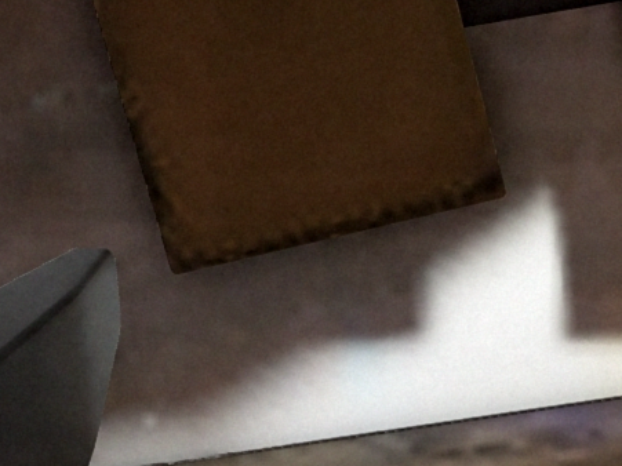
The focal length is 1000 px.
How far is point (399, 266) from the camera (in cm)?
15.5
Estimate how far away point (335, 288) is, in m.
0.15
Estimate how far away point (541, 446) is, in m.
0.15
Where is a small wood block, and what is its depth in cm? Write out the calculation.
Position in the image: (269, 134)
Edges: (124, 110), (463, 25)
Apparent size = √((463 - 124)² + (110 - 25)²) = 349 px
True size ≈ 4.5 cm
Depth = focal length · true size / apparent size = 1000 · 4.5 / 349 = 12.9 cm
